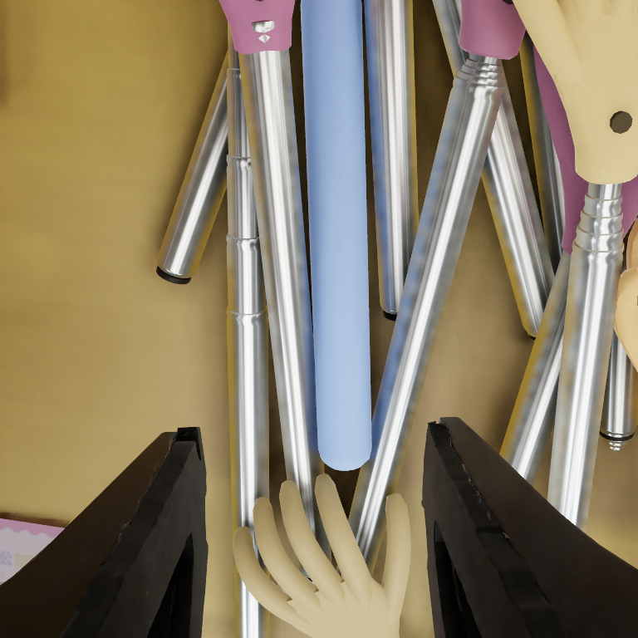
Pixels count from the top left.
Q1. how far away is the spot at pixel (549, 92) from the camera in this shot
A1. 14.4 centimeters

Q2. how far away is the blue rod at pixel (323, 46) from the camera in this shot
A2. 15.0 centimeters

Q3. how far away is the spot at pixel (241, 620) from the camera in this shot
A3. 20.1 centimeters

